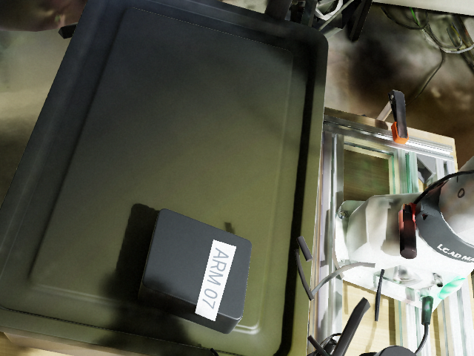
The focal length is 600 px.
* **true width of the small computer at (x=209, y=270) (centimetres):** 11.8
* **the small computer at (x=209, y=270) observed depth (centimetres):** 68.1
